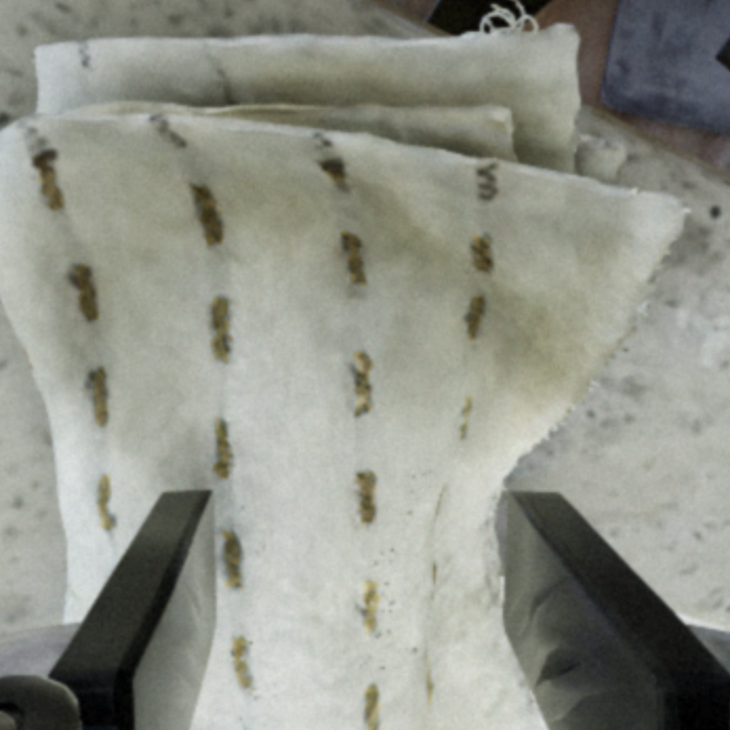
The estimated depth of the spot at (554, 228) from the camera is 7.7 centimeters.
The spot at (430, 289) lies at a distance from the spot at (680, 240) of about 7.7 centimeters.
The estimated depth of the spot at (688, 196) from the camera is 13.2 centimeters.
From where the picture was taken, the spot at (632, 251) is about 7.5 centimeters away.
